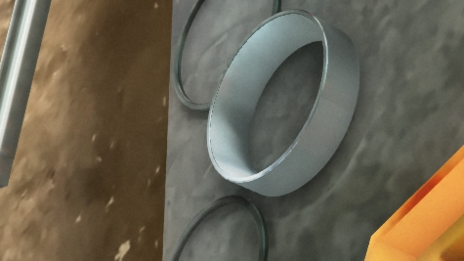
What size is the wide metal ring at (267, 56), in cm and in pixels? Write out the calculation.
Physical span ≈ 7.9 cm
Edge pixels: (242, 186), (325, 20)
Apparent span = √((325 - 242)² + (186 - 20)²) = 186 px
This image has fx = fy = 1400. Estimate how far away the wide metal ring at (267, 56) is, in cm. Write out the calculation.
Distance = focal length · physical span / apparent span = 1400 · 7.9 / 186 = 59.5 cm
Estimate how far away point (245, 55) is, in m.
0.639
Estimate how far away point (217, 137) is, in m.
0.635
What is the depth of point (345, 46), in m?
0.595
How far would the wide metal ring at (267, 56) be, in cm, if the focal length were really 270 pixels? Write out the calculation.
Distance = focal length · physical span / apparent span = 270 · 7.9 / 186 = 11.5 cm
